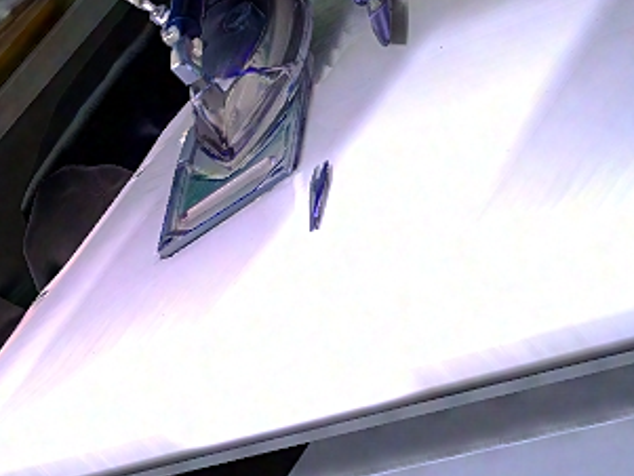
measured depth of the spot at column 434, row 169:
8.7ft
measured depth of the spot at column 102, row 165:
12.7ft
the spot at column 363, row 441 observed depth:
9.1ft
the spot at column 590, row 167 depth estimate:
8.0ft
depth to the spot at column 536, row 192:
8.1ft
